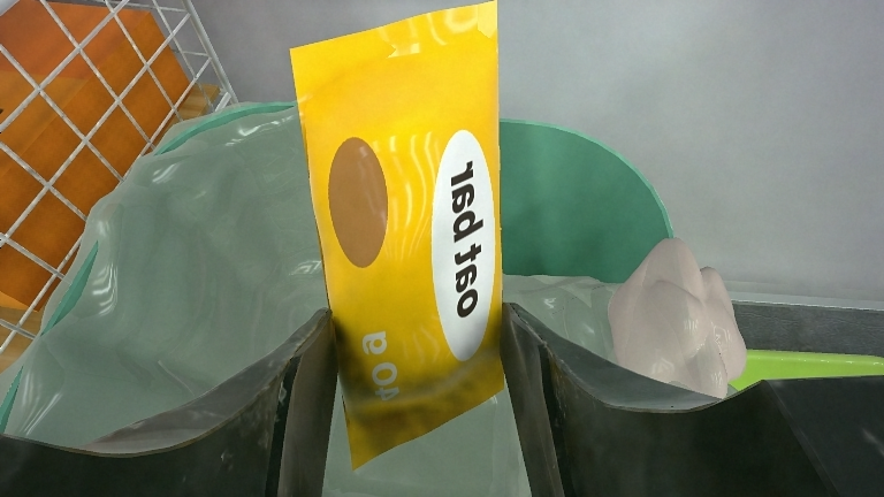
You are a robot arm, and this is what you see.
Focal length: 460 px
**Exercise: find the lateral displacement from the fingertips to the wire shelf at pixel (12, 344).**
Roughly 14.3cm to the left for the wire shelf at pixel (12, 344).

